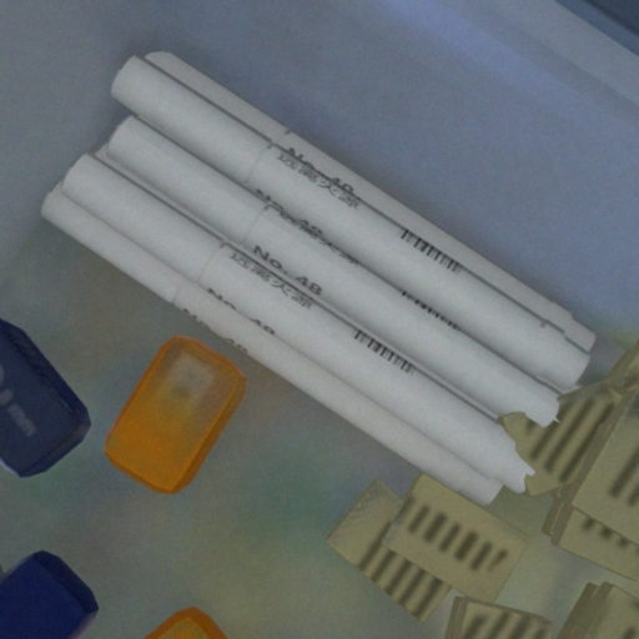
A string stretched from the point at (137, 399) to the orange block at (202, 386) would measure 1.7 centimeters.
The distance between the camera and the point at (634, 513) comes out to 30.1 centimeters.
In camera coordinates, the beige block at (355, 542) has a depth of 32.8 centimeters.
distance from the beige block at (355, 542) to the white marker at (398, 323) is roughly 5.7 centimeters
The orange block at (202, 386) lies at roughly 32.2 centimeters from the camera.
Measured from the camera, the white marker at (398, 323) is 32.0 centimeters away.
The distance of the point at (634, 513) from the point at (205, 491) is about 11.0 centimeters.
